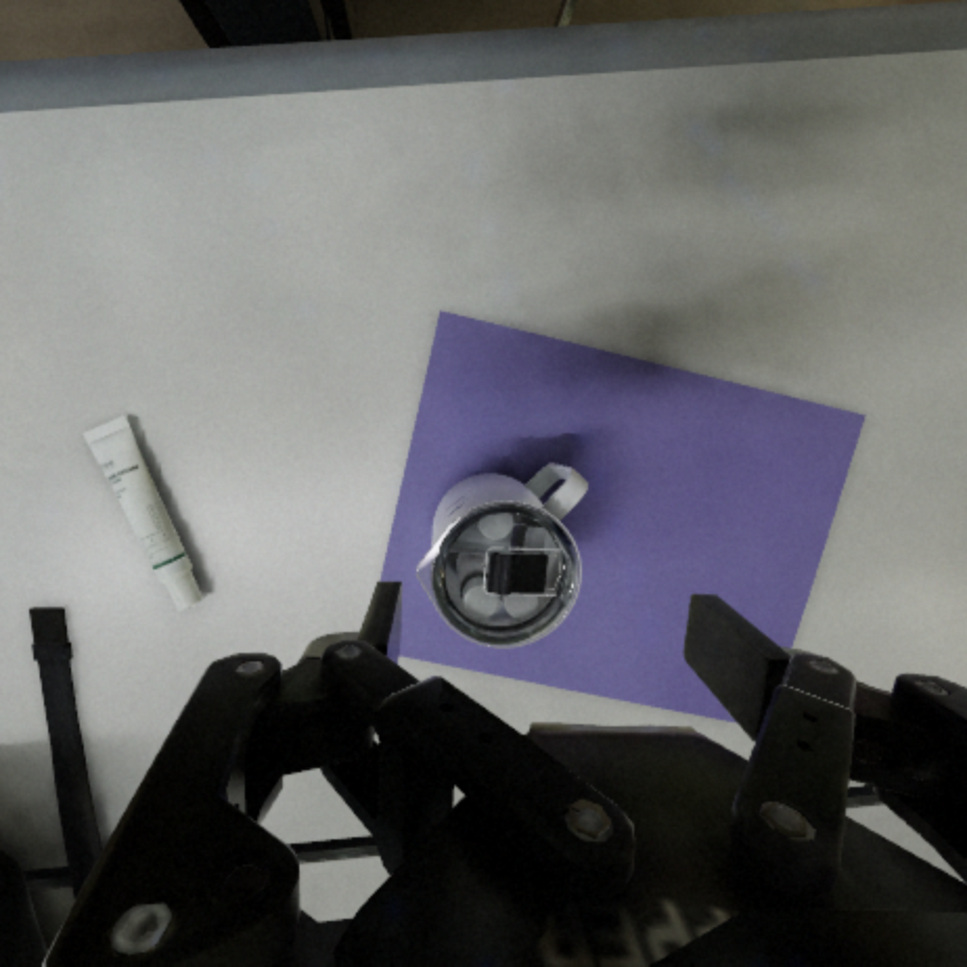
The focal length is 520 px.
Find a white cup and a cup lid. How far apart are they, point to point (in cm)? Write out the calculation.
White cup: at (486, 488), depth ≈ 32.7 cm
Cup lid: at (495, 605), depth ≈ 30.1 cm
Difference across the image ≈ 6.7 cm
Depth difference = 32.7 − 30.1 = 2.6 cm
Straight-line distance = √(difference across the image² + depth difference²) = √(6.7² + 2.6²) = 7.2 cm
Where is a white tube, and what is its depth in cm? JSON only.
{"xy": [143, 511], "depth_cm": 36.3}
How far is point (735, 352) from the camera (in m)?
0.383
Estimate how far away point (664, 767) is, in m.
0.083
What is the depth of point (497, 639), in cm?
29.6
